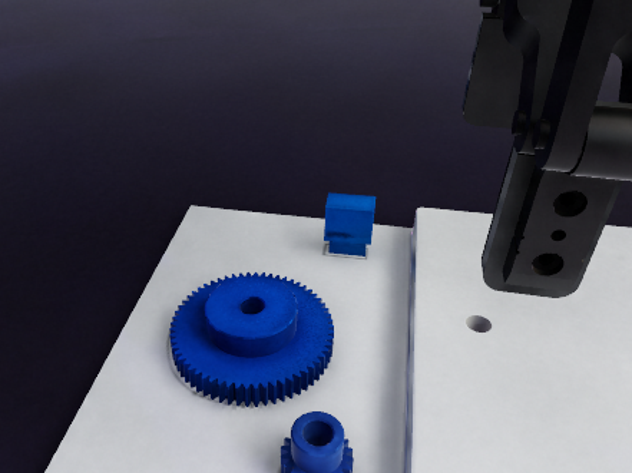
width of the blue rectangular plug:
0.02 metres
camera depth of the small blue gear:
0.19 metres
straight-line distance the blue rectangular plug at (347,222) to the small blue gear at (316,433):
0.11 metres
